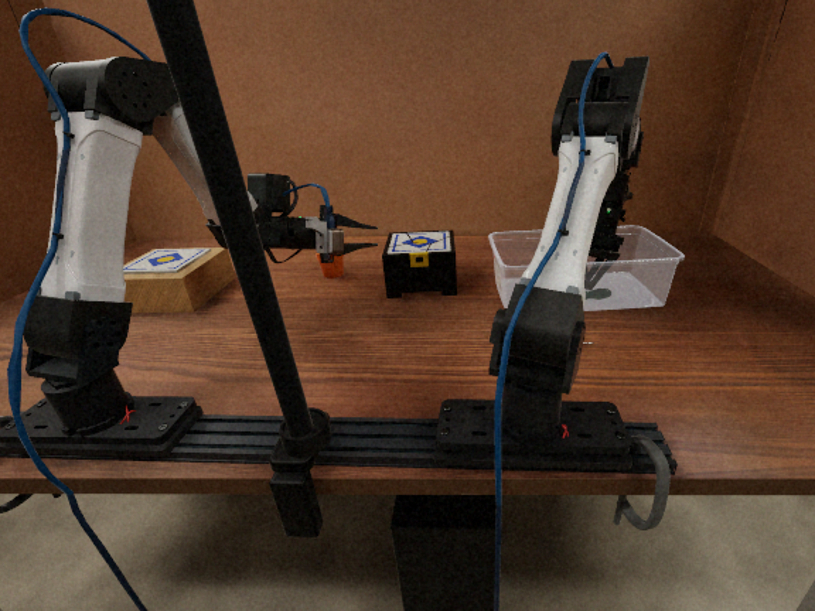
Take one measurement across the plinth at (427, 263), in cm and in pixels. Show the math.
Actual size ≈ 13.5 cm
Edge pixels: (383, 265), (455, 262)
Size in pixels = √((455 - 383)² + (265 - 262)²) = 72 px
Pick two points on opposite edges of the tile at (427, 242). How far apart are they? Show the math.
Actual size ≈ 11.9 cm
Edge pixels: (390, 242), (449, 242)
Size in pixels = 449 - 390 = 59 px
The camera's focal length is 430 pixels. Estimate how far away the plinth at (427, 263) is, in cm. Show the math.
Depth = focal length × actual size / size in pixels = 430 × 13.5 / 72 = 80.6 cm
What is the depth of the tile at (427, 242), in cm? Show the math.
Depth = focal length × actual size / size in pixels = 430 × 11.9 / 59 = 86.7 cm
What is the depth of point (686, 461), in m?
0.46
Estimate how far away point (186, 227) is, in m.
1.20
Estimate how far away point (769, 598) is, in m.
1.01
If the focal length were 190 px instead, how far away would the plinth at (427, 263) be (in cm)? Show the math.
Depth = focal length × actual size / size in pixels = 190 × 13.5 / 72 = 35.6 cm
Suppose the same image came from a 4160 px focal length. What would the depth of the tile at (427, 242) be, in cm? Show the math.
Depth = focal length × actual size / size in pixels = 4160 × 11.9 / 59 = 839.1 cm
